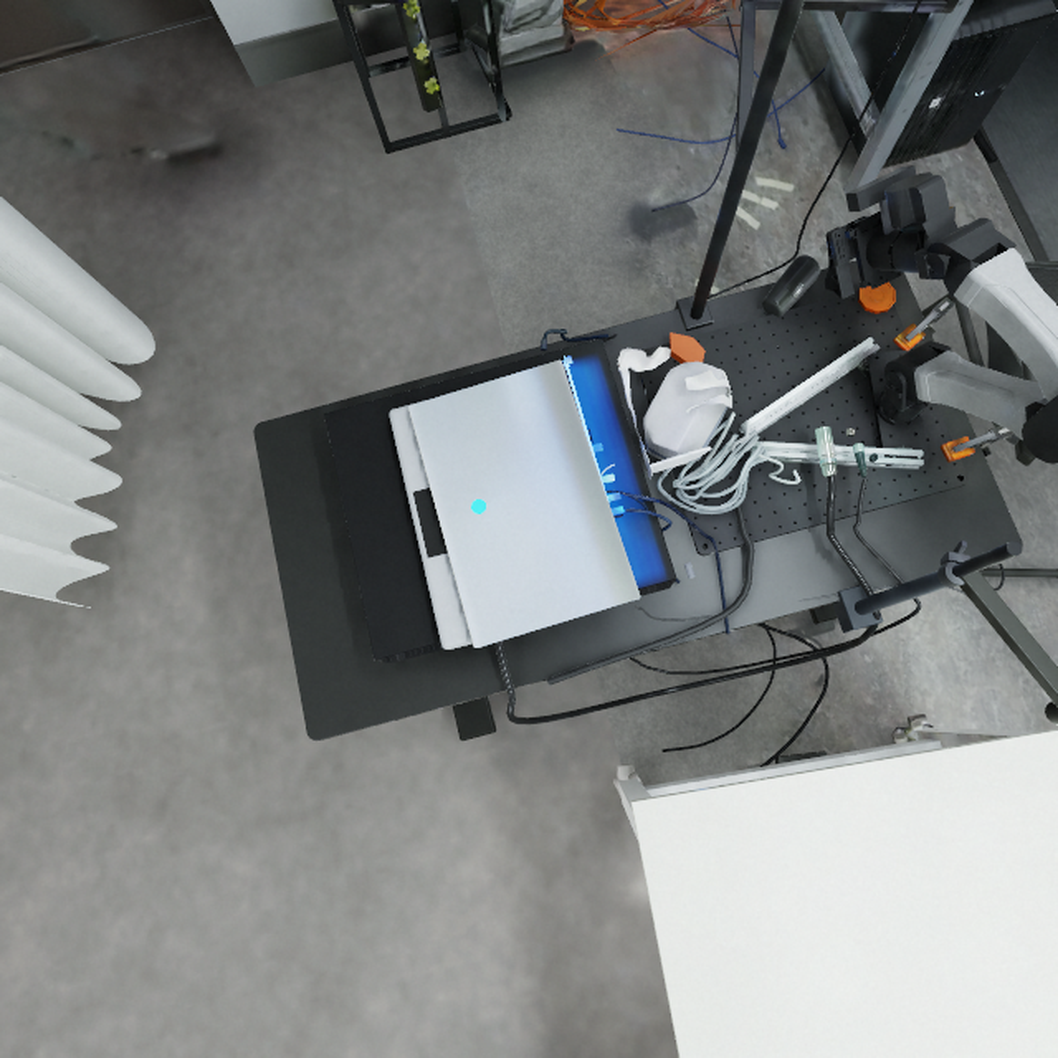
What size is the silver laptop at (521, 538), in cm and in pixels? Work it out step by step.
Actual size ~ 39.7 cm
Edges: (475, 385), (548, 626)
Size in the image = sqrt((548 - 475)**2 + (626 - 385)**2) = 252 px
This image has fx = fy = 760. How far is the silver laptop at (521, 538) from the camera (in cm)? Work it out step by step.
Distance from the camera = focal length * actual size / size in the image = 760 * 39.7 / 252 = 119.7 cm
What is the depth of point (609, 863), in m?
1.832
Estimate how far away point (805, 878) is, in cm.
112.6
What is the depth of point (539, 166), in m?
2.310
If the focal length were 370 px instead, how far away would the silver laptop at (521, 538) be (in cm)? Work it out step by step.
Distance from the camera = focal length * actual size / size in the image = 370 * 39.7 / 252 = 58.3 cm
